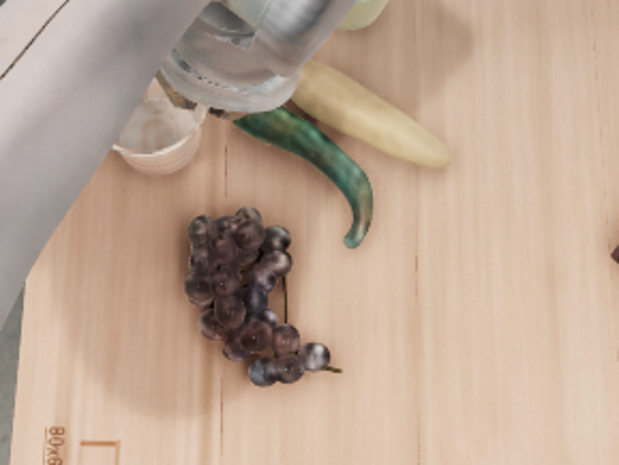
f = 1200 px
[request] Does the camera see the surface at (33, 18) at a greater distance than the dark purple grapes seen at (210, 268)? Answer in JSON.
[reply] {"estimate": false}
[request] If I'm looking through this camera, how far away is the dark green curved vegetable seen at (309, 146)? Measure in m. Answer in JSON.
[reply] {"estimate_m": 0.923}
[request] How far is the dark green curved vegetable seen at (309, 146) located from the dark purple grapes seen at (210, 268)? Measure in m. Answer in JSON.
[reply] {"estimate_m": 0.124}
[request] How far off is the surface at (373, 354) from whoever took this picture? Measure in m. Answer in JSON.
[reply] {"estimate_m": 0.907}
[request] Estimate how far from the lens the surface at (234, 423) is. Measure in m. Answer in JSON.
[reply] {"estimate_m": 0.891}
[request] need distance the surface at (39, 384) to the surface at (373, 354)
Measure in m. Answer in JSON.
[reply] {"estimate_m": 0.253}
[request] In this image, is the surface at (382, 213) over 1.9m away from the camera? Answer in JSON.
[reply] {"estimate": false}
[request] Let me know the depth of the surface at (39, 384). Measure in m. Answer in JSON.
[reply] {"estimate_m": 0.896}
